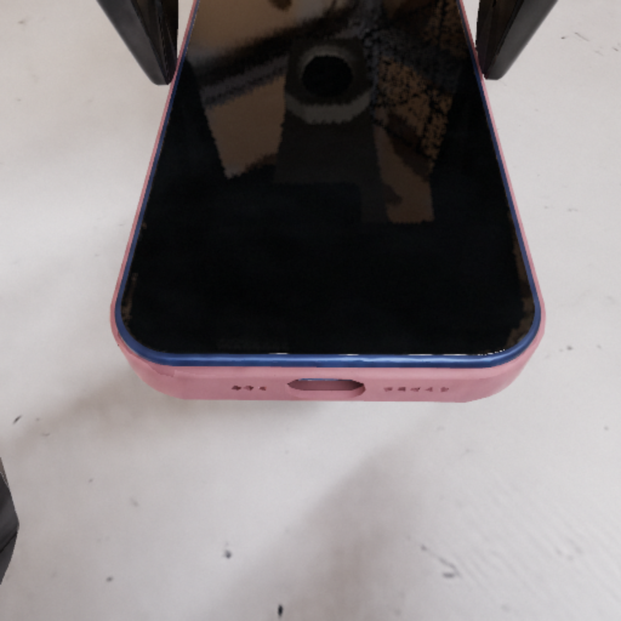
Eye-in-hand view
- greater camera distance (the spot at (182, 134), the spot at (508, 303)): The spot at (182, 134).
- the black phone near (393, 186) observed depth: 10.7 centimetres.
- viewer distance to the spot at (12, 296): 19.3 centimetres.
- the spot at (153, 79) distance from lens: 12.8 centimetres.
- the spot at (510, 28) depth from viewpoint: 11.2 centimetres.
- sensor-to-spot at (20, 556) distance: 14.7 centimetres.
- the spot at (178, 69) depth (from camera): 13.1 centimetres.
